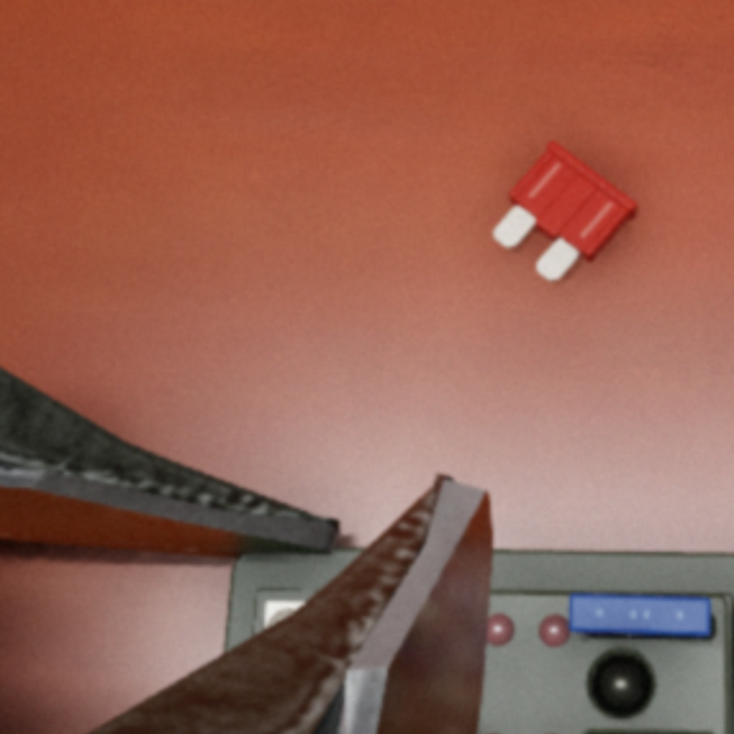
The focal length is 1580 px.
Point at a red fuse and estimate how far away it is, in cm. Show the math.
Location: (571, 188)
Endpoints: (517, 182), (603, 250)
Apparent size = √((603 − 517)² + (250 − 182)²) = 110 px
Actual size ≈ 1.9 cm
Distance = focal length × actual size ÷ apparent size = 1580 × 1.9 ÷ 110 = 27.3 cm
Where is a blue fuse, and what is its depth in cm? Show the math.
Location: (671, 622)
Endpoints: (569, 613), (710, 617)
Apparent size = √((710 − 569)² + (617 − 613)²) = 141 px
Actual size ≈ 1.9 cm
Distance = focal length × actual size ÷ apparent size = 1580 × 1.9 ÷ 141 = 21.3 cm
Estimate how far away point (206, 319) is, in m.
0.27
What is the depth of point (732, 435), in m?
0.26
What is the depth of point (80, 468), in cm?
21.3
